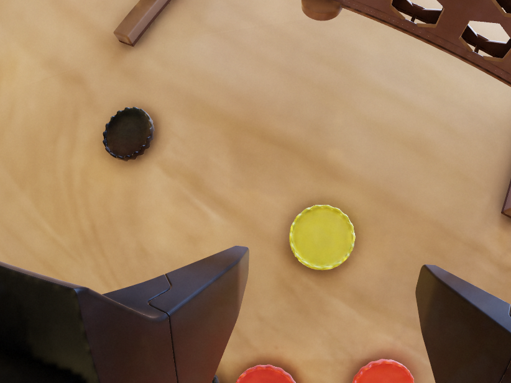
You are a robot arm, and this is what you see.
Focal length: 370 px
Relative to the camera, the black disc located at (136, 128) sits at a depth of 7.6 inches.
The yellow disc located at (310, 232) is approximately 1.3 inches in width.
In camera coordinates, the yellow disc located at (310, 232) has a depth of 7.0 inches.
